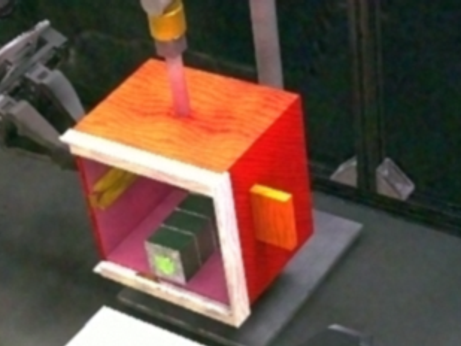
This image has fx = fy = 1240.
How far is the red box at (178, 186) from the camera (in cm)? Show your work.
Physical size ≈ 18.9 cm
Edges: (92, 221), (304, 137)
Size in pixels = √((304 - 92)² + (221 - 137)²) = 228 px
Distance = focal length × physical size / size in pixels = 1240 × 18.9 / 228 = 102.8 cm
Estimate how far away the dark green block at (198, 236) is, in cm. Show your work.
Physical size ≈ 4.9 cm
Edges: (173, 210), (214, 253)
Size in pixels = √((214 - 173)² + (253 - 210)²) = 59 px
Distance = focal length × physical size / size in pixels = 1240 × 4.9 / 59 = 103.0 cm
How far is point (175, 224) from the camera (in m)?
1.02
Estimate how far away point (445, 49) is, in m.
1.01
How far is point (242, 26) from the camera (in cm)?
113.3
